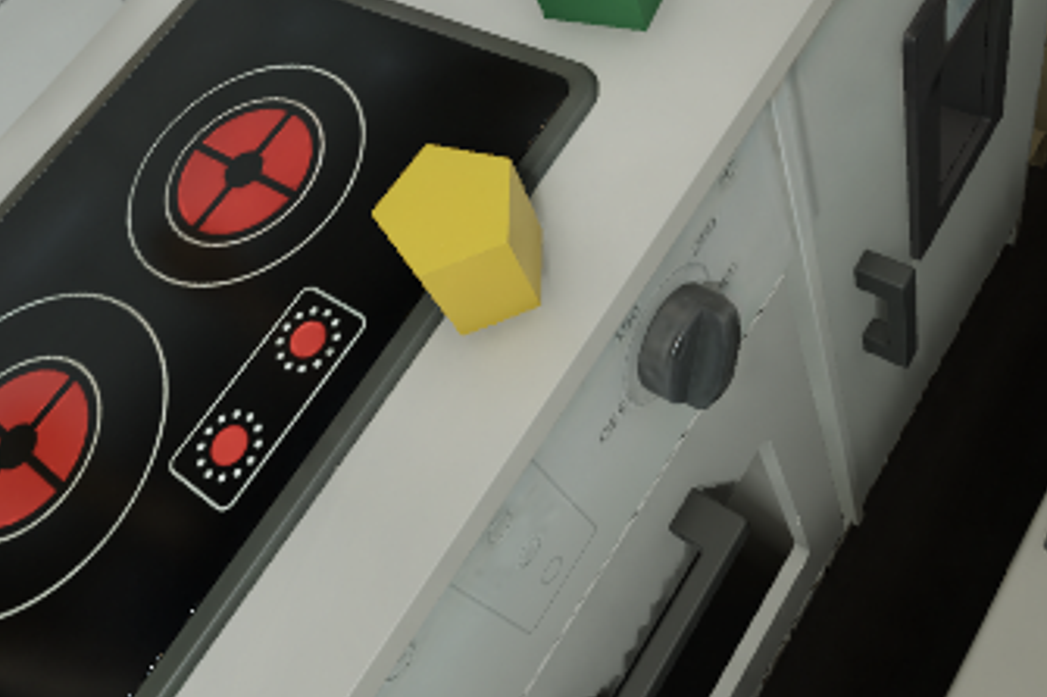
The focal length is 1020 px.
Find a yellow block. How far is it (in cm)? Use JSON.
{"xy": [495, 226], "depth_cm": 25.8}
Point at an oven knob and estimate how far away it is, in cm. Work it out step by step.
Pixel: (695, 317)
Endpoints: (673, 402), (711, 287)
Span in the image = sqrt((711 - 673)**2 + (402 - 287)**2) = 121 px
Real span ~ 4.0 cm
Distance = focal length * real span / span in the image = 1020 * 4.0 / 121 = 33.7 cm
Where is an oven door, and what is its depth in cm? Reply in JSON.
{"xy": [761, 526], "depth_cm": 57.5}
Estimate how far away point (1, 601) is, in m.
0.290
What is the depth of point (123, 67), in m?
0.401
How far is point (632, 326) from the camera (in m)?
0.320
